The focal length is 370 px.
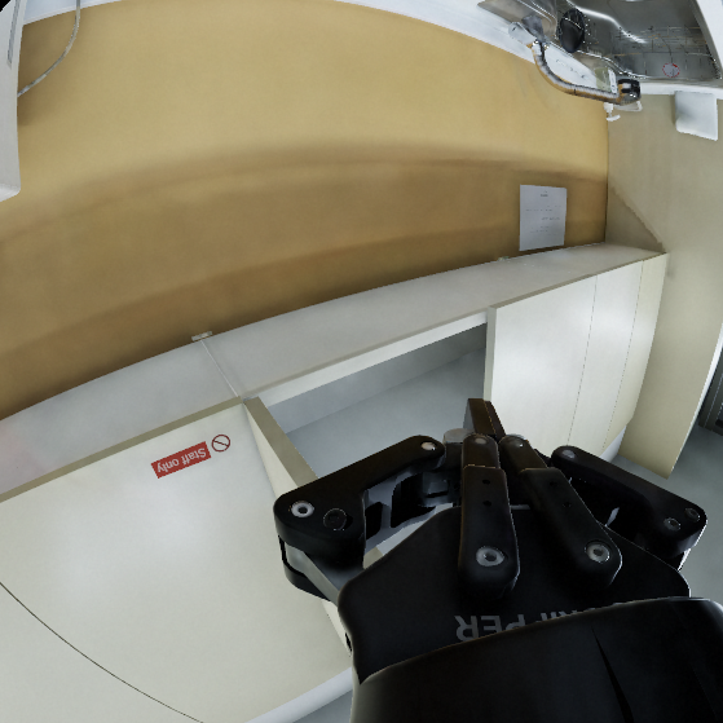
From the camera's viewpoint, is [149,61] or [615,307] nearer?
[149,61]

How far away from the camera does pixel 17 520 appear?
26.2 cm

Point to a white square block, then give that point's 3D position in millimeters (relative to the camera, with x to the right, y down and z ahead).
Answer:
(704, 107), at (1185, -949, 704)

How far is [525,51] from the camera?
763 millimetres

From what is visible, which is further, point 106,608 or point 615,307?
point 615,307

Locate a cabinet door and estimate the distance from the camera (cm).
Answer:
[290,464], 28.9 cm

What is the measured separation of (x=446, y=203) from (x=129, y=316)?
727 mm

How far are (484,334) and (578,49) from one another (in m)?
1.023

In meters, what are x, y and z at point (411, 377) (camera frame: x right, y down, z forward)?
(0.129, 0.040, 0.951)

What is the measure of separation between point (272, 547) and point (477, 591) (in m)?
0.491

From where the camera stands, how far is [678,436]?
1261mm

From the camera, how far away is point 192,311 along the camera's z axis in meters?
0.614

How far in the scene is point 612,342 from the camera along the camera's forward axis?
95.3 centimetres

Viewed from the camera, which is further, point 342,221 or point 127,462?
point 342,221

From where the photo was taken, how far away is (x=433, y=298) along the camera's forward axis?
0.690 m

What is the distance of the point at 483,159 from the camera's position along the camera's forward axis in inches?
33.44

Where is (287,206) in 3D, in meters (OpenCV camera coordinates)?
(-0.141, -0.285, 0.644)

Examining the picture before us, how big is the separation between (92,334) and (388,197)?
2.082 ft

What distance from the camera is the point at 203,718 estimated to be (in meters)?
0.508
